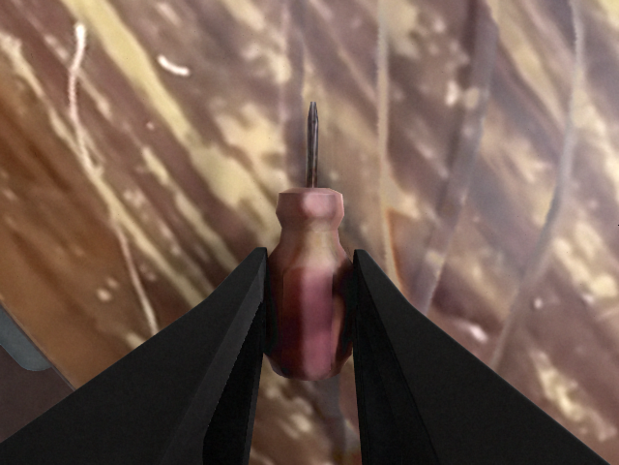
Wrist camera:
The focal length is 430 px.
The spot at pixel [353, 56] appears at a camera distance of 13 cm.
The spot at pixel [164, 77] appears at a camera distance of 13 cm.
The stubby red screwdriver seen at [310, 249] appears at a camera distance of 11 cm.
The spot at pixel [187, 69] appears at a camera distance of 13 cm.
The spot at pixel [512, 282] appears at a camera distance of 14 cm.
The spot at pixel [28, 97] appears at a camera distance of 13 cm.
